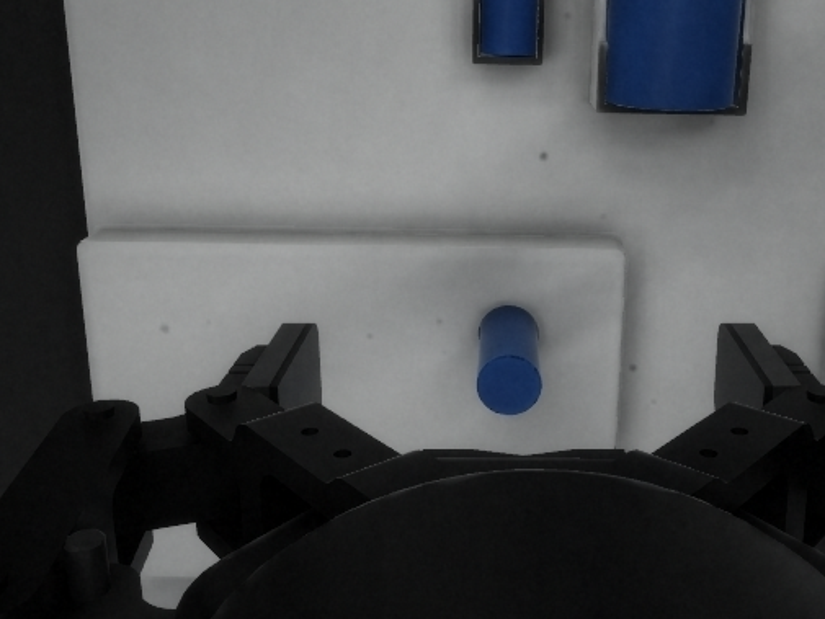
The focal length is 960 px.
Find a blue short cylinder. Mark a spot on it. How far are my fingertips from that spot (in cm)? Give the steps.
Where the fingertips would meet: at (517, 355), depth ≈ 21.3 cm
Blue short cylinder: at (508, 348), depth ≈ 23.8 cm
Ahead = object depth - fingertip depth = 23.8 - 21.3 = 2.5 cm
Right of the fingertips ≈ -0.2 cm
Down from the fingertips ≈ 0.1 cm
Distance = √(ahead² + right² + down²) = √(2.5² + (-0.2)² + 0.1²) = 2.5 cm
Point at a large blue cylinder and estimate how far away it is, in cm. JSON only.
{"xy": [685, 22], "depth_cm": 22.8}
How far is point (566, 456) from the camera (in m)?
0.146
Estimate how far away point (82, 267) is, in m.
0.265
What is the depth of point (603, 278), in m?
0.266
